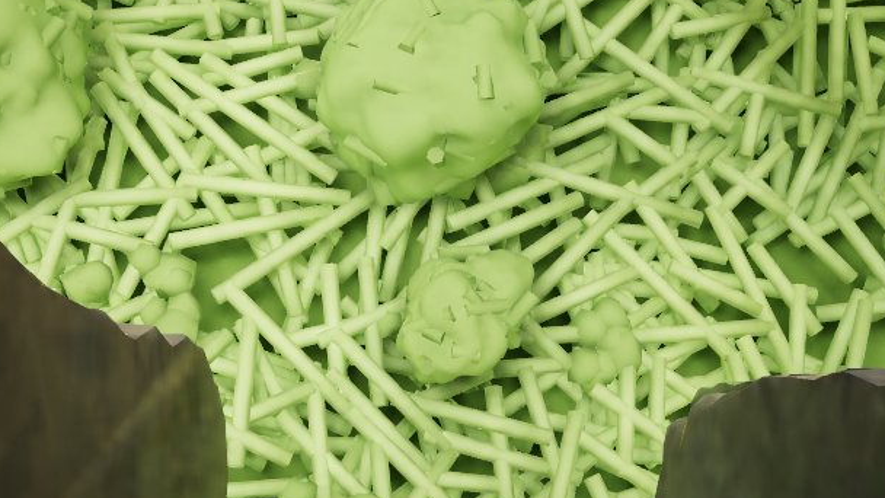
* **end effector advance needed to reach pixel (21, 34):** 50 mm
* **pixel (21, 34) side-to-side offset from the jaws:** left 38 mm
